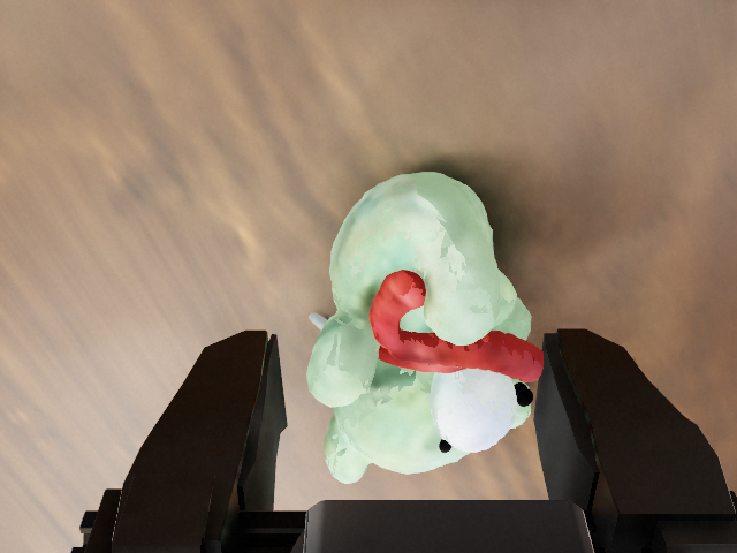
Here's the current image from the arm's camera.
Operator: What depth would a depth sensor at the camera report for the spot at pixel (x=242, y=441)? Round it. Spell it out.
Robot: thirteen centimetres
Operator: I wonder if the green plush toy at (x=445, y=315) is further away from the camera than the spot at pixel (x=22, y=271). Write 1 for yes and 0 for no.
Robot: 0
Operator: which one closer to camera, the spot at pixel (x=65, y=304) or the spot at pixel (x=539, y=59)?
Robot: the spot at pixel (x=539, y=59)
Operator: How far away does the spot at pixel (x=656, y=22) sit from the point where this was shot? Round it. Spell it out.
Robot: fourteen centimetres
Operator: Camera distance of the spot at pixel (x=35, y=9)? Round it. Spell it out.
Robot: fourteen centimetres
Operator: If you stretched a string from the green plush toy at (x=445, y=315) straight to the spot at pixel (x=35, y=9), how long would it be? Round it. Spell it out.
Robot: nine centimetres
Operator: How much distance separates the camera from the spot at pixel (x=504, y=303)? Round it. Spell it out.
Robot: fifteen centimetres
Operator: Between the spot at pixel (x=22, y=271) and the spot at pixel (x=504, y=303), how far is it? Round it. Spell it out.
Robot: ten centimetres
